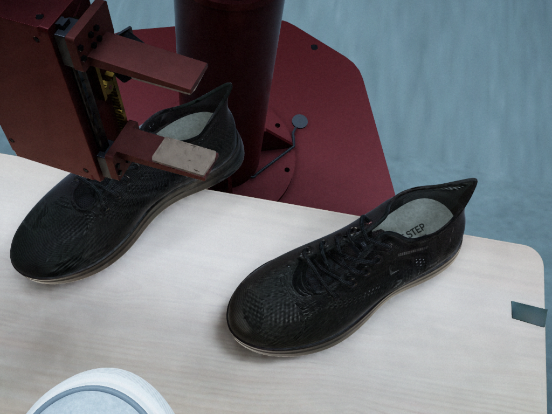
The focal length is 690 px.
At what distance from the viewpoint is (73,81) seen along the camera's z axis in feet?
1.406

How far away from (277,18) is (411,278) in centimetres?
33.4

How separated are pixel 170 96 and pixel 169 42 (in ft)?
0.383

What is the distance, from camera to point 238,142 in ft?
2.504

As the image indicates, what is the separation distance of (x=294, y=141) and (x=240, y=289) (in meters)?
0.544

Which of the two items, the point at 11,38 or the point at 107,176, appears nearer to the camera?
the point at 11,38

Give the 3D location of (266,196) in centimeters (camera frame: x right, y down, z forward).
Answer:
(-1.5, -1.7, 114.1)

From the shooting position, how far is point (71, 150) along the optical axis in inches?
19.03

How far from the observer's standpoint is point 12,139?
505mm

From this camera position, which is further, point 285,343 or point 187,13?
point 187,13

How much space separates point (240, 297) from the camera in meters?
0.673

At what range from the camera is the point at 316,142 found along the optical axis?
1.204 m

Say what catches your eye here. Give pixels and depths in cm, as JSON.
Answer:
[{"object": "black sneaker", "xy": [315, 274], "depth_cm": 66.3}]

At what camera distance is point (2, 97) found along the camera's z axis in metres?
0.462

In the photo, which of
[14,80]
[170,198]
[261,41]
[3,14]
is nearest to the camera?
[3,14]

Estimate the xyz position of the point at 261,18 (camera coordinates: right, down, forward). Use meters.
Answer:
(-0.016, -0.208, 0.769)

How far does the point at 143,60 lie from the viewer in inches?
16.12

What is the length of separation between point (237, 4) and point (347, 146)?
52.3 cm
